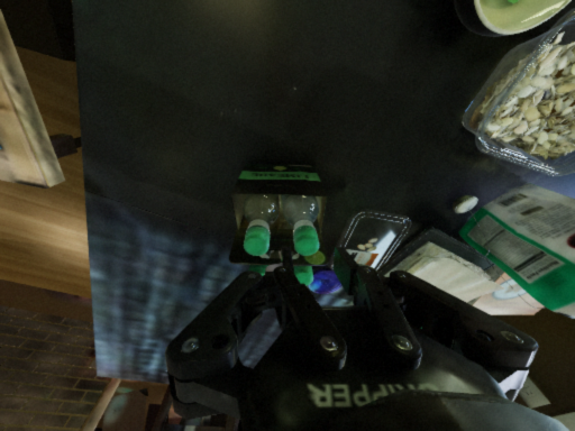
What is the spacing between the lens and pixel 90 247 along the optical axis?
400 millimetres

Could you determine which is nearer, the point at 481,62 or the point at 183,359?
the point at 183,359

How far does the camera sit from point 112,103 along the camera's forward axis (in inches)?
10.31

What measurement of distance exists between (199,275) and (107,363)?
646mm

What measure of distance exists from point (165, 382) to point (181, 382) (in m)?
1.12

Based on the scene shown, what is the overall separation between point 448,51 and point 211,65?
11.79 inches

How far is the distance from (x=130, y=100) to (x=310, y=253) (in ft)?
1.02

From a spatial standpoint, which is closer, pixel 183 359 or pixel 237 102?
pixel 183 359

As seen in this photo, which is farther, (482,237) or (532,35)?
(482,237)

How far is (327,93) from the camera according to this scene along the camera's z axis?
0.26m

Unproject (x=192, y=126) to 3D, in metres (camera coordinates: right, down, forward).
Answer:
(-0.138, -0.130, 0.281)

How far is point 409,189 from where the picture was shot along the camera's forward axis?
0.35 meters

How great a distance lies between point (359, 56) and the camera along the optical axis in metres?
0.24

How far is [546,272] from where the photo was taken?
27.6 cm

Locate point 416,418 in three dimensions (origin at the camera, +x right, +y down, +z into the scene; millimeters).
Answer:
(21, 33, 32)

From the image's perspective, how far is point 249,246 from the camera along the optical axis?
192 mm

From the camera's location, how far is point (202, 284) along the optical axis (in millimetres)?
478
